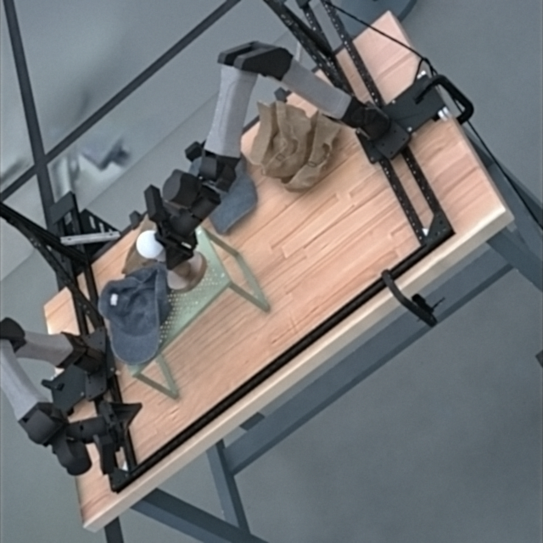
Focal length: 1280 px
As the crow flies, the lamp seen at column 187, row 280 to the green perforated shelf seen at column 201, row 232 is 0.7 feet.
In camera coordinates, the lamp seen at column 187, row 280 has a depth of 9.1 feet.
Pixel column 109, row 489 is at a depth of 9.8 feet.
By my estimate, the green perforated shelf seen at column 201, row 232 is 9.7 feet from the camera.
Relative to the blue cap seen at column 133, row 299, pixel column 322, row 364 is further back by 3.1 feet.
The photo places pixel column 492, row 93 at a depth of 13.1 feet.
